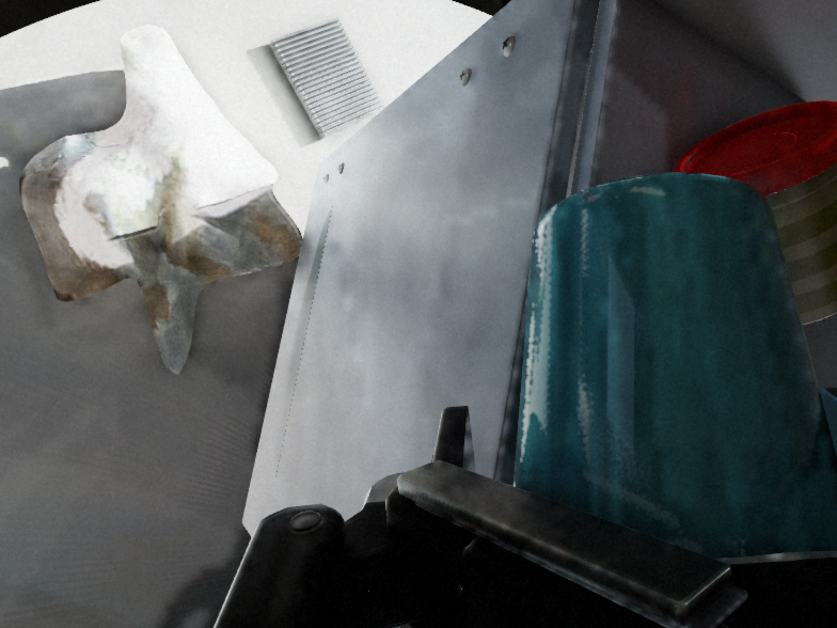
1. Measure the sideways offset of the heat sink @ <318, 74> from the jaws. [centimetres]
17.3 centimetres left
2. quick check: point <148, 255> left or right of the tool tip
Left
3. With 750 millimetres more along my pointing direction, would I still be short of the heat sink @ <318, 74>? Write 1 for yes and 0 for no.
0
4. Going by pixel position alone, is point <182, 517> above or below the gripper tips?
Below
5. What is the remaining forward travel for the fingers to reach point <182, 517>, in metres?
0.241 metres
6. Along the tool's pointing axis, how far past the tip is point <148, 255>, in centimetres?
24.1 centimetres
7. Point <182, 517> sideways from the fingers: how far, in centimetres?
26.2 centimetres left
